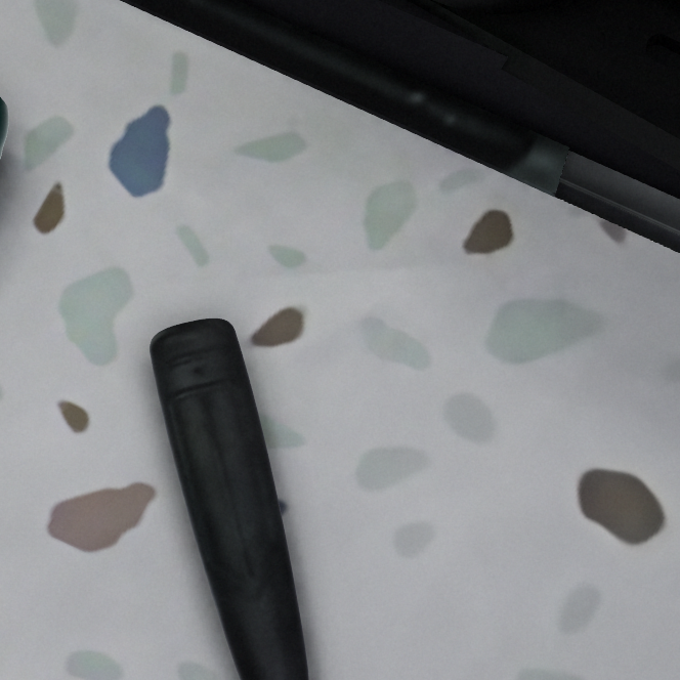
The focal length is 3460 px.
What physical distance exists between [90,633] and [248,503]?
40 mm

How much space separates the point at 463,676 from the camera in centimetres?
67.3

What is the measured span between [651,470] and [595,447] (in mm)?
12

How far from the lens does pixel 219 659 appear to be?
2.207ft

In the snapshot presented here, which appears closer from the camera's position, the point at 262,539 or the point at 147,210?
the point at 262,539

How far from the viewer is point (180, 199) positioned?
71.6 cm

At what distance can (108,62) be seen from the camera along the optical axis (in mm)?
729

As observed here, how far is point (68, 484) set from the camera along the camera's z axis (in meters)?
0.687

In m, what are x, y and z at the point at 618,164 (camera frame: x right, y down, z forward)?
(0.058, -0.036, 0.719)

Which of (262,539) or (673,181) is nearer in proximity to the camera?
(262,539)

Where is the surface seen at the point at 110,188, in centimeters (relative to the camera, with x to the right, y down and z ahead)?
(-4.8, -3.1, 71.6)

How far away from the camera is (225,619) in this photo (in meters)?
0.664

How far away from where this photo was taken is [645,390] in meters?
0.701

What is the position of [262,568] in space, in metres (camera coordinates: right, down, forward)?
(-0.015, 0.044, 0.666)

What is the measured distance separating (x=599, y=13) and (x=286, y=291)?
8.5 cm

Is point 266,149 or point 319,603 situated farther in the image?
point 266,149

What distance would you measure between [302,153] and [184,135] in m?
0.025

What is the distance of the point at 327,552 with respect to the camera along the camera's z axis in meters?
0.683

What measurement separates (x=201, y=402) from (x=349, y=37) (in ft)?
0.307

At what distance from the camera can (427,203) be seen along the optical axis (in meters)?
0.718

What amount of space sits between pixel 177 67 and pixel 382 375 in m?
0.083
